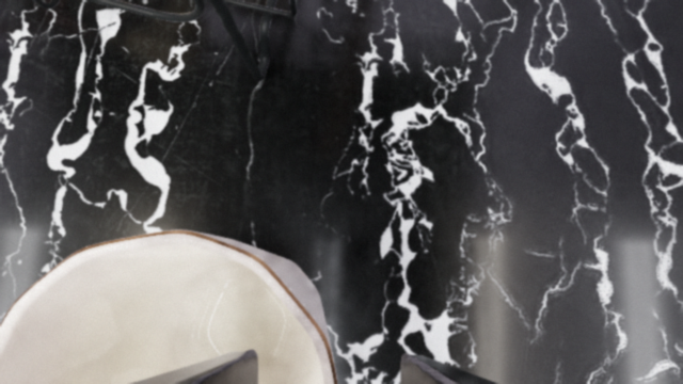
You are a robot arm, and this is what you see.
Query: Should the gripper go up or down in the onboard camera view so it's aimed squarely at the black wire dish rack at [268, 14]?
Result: Up.
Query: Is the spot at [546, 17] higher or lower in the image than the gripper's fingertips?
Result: Higher.
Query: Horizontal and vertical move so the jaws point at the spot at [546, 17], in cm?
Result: Right: 12.0 cm, then up: 5.8 cm.
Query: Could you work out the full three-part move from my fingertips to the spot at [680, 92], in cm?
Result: Right: 19.2 cm, then up: 2.1 cm, then forward: 16.2 cm.
